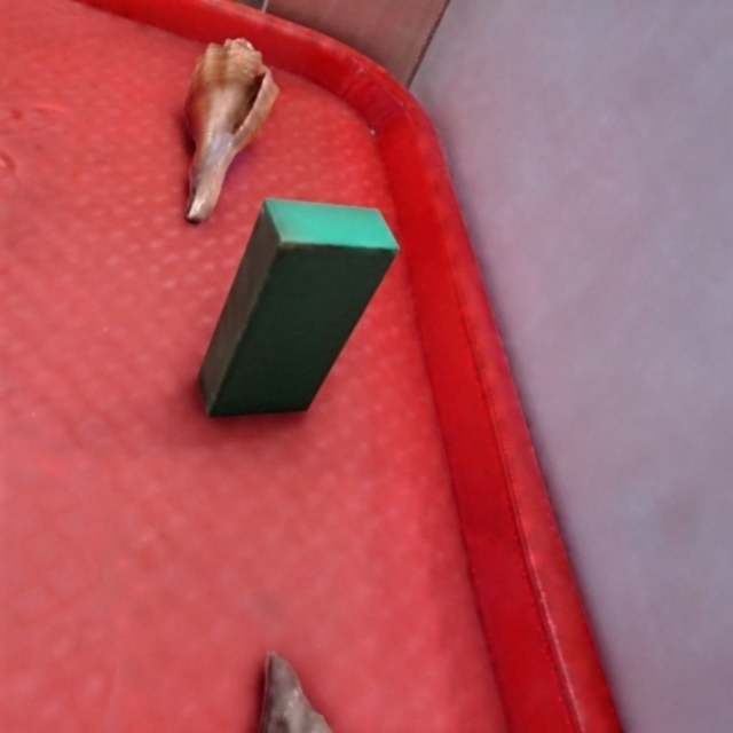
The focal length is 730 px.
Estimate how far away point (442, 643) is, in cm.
17.3
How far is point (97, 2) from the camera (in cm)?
29.4
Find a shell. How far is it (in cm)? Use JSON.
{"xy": [247, 88], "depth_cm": 25.7}
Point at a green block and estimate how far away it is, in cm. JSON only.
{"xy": [283, 306], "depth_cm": 16.2}
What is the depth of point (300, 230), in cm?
15.0
